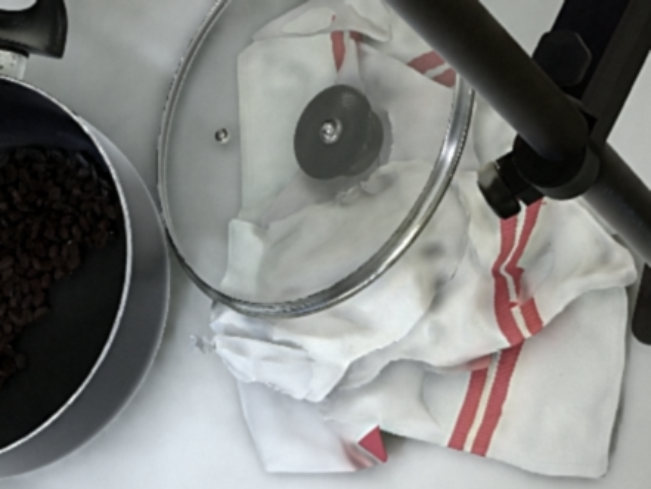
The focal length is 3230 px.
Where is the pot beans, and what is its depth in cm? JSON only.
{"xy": [2, 339], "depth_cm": 202.5}
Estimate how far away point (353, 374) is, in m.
1.915
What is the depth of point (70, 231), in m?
2.026
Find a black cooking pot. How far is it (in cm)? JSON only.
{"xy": [101, 364], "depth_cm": 189.3}
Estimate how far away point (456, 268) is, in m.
1.893
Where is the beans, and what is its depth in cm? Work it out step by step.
Position in the image: (5, 262)
Endpoints: (4, 280), (55, 234)
Span in the image = √((55 − 4)² + (280 − 234)²) = 69 px
Real span ≈ 4.3 cm
Depth = focal length × real span ÷ span in the image = 3230 × 4.3 ÷ 69 = 201.3 cm
